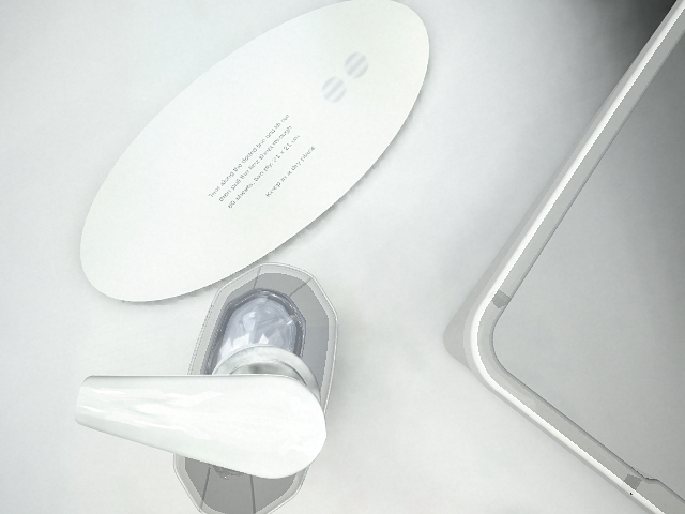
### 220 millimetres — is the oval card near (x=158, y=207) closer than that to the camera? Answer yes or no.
no

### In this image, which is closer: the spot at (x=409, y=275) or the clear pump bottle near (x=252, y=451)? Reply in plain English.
The clear pump bottle near (x=252, y=451) is nearer the lens.

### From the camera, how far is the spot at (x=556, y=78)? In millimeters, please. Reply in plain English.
327 millimetres, roughly.

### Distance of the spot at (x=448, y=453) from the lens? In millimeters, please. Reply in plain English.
Close to 296 millimetres.

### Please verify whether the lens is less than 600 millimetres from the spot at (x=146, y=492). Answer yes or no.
yes

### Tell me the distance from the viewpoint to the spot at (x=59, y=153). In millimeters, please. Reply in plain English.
It's about 285 millimetres away.

